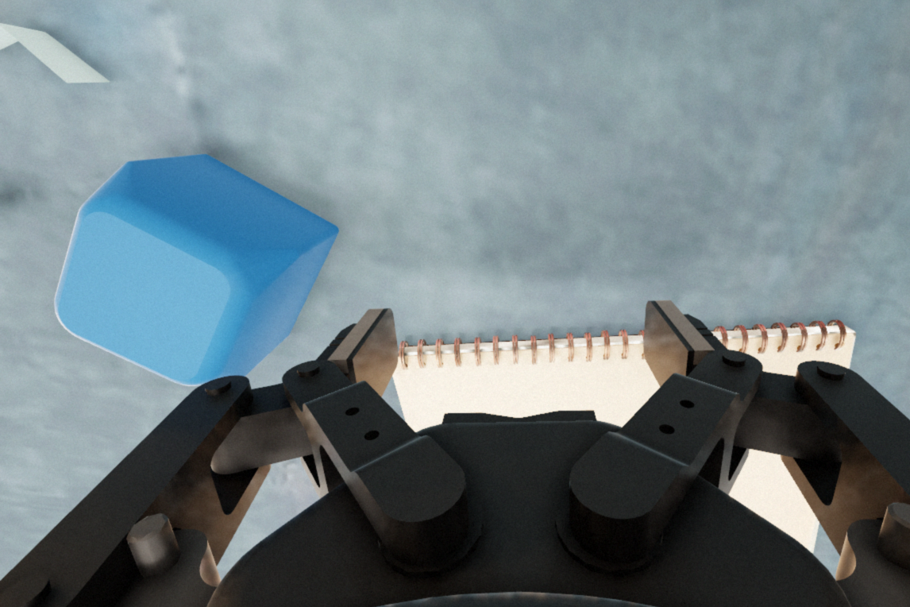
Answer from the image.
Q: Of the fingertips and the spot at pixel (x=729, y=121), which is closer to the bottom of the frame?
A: The fingertips.
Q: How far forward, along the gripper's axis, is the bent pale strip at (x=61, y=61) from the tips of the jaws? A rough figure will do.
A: 3 centimeters.
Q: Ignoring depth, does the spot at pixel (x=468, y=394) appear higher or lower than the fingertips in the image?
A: Lower.
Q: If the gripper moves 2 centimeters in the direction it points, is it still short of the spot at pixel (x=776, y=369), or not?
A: Yes.
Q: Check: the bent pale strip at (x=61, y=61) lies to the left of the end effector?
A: Yes.
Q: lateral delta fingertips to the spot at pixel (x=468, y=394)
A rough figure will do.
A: 2 centimeters to the left.
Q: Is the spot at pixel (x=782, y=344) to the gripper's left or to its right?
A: Right.
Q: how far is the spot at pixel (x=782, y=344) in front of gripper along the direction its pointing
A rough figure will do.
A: 3 centimeters.
